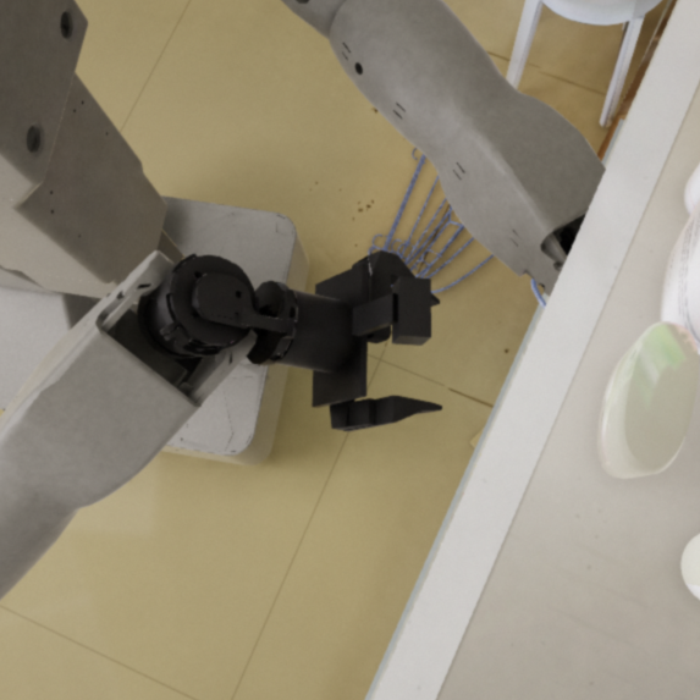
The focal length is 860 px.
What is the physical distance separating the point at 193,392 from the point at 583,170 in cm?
35.3

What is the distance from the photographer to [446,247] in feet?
6.37

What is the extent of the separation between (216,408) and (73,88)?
801mm

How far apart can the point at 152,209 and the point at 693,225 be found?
3.175ft

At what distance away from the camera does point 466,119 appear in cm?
69.3

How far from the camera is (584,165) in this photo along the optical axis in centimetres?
68.9

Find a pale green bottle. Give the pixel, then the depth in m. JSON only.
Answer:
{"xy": [628, 442], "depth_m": 0.403}

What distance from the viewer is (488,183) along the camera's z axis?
2.259 ft

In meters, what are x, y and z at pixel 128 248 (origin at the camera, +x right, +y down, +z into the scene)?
(-0.305, -0.140, 1.206)

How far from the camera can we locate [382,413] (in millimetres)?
655

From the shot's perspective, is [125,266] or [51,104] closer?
[51,104]

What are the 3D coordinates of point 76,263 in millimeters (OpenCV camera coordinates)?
(-339, -108, 1086)

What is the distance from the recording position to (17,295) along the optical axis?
152.4cm

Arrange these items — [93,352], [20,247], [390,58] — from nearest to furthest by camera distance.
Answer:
[93,352] → [390,58] → [20,247]

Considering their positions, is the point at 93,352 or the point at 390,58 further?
the point at 390,58

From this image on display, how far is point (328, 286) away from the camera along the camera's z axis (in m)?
0.69

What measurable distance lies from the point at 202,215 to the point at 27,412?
1.24 meters

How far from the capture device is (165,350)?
0.61m
